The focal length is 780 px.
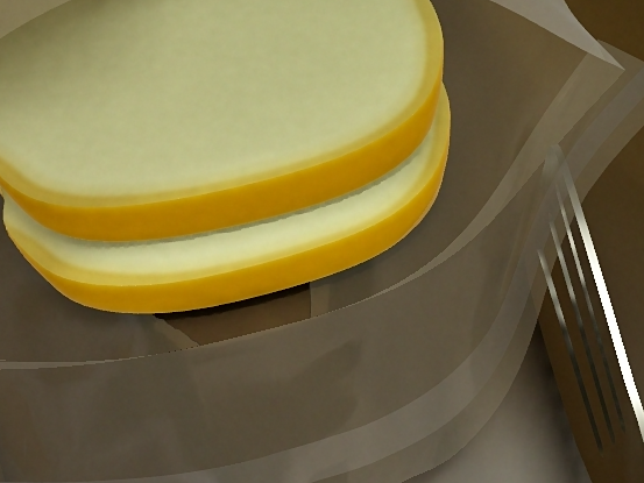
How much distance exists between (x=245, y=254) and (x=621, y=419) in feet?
0.241

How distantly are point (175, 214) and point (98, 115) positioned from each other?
0.090 ft

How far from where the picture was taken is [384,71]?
0.515 feet

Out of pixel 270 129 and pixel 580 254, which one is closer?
pixel 580 254

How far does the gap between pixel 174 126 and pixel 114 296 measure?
0.119 feet

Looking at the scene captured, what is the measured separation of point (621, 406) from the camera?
0.118 meters

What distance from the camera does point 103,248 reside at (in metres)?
0.157

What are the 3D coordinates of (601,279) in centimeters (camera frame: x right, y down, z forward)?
(4.1, 0.6, 11.8)

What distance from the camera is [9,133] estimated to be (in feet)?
0.512

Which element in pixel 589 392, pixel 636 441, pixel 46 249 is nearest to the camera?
pixel 636 441

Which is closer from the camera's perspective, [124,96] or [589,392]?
[589,392]

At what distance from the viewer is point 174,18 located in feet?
0.553

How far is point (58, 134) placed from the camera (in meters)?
0.155

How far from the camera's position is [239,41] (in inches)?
6.45

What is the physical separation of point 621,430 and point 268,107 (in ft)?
0.280

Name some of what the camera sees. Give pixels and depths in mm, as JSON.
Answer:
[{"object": "white bread slice", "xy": [340, 233], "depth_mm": 156}]

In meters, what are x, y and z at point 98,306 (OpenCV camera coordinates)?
(-0.047, 0.014, 0.163)

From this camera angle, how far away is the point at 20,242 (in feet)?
0.525
